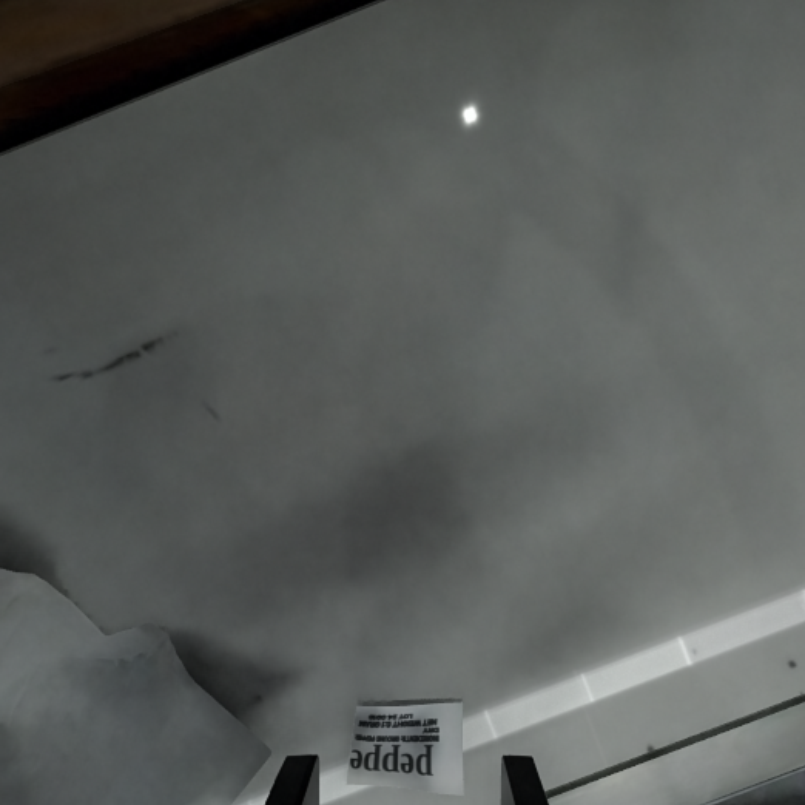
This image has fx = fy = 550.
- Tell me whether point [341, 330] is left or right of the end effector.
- Left, I think.
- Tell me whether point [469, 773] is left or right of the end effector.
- Right, I think.
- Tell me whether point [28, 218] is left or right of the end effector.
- Left, I think.
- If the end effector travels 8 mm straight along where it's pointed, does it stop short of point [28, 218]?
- Yes.
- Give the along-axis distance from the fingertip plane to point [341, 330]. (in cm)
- Something like 2 cm.
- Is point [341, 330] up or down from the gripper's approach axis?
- The gripper should go up.
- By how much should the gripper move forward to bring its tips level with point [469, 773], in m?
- It's 0.02 m.
